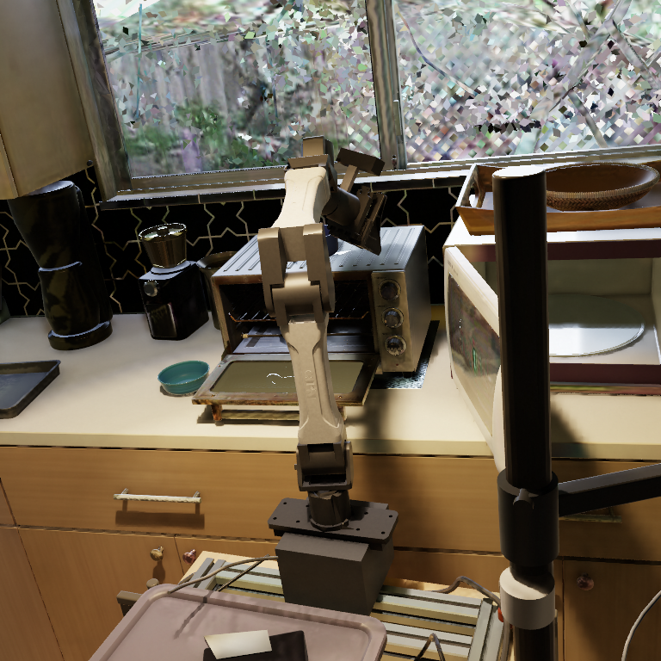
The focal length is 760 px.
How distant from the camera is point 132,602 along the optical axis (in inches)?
47.63

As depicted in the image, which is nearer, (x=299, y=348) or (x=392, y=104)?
(x=299, y=348)

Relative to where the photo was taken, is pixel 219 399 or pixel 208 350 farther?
pixel 208 350

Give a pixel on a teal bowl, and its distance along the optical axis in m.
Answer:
[194,370], 1.751 m

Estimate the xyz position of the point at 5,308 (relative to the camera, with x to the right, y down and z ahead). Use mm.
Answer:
(-976, -66, 2292)

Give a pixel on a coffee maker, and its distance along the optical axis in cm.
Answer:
[66, 274], 195.3 cm

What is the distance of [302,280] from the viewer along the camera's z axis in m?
1.045

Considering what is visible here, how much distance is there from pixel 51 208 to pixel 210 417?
0.713 meters

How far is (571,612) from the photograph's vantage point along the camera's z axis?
147.6 cm

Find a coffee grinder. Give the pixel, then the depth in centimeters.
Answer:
(171, 320), 194.6 centimeters

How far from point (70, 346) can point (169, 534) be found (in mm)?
624

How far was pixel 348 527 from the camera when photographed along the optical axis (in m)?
1.167

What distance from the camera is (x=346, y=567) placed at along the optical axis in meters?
1.130

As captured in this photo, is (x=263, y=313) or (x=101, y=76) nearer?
(x=263, y=313)

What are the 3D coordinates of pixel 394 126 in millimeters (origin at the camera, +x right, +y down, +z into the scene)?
(158, -504, 1881)

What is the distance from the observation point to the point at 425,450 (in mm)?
1401

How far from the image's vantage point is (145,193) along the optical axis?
2108 millimetres

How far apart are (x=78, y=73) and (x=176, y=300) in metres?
0.642

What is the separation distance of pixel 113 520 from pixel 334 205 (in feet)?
2.871

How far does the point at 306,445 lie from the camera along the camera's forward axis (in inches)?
44.59
